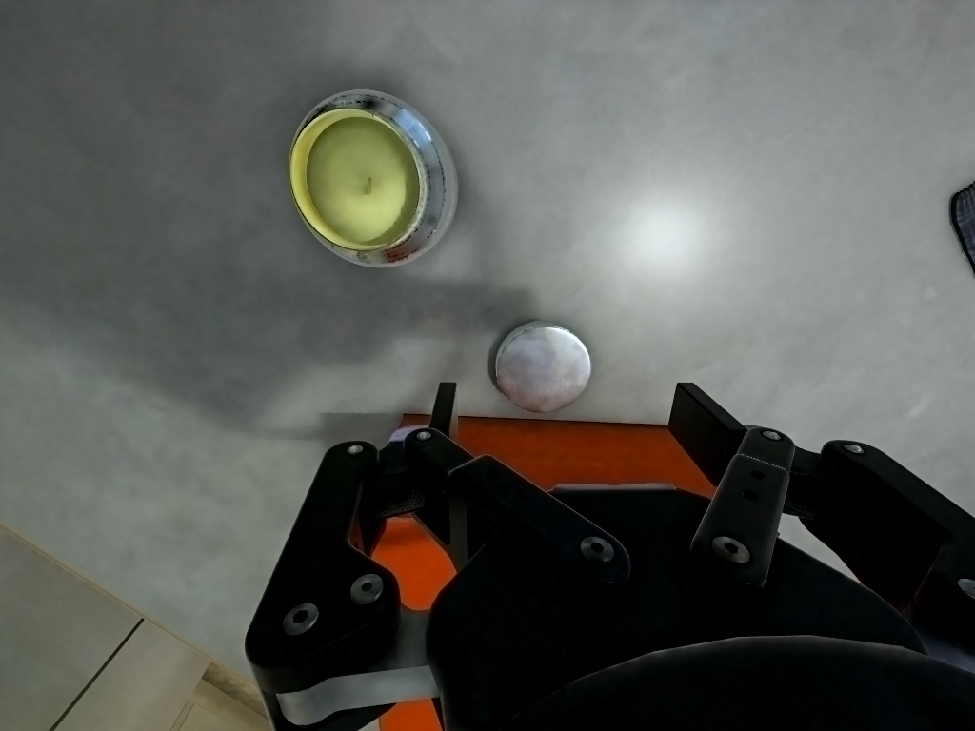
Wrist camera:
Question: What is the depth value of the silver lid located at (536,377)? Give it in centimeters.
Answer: 26.2

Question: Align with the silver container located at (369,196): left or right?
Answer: left

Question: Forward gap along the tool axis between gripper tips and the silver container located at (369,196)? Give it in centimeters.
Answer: 5.2

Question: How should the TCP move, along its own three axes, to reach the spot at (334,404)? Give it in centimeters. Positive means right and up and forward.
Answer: [-14.4, -6.0, 9.8]

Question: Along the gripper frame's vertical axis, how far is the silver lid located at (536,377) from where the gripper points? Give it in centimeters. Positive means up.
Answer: -3.3

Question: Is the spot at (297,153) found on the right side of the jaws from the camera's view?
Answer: no

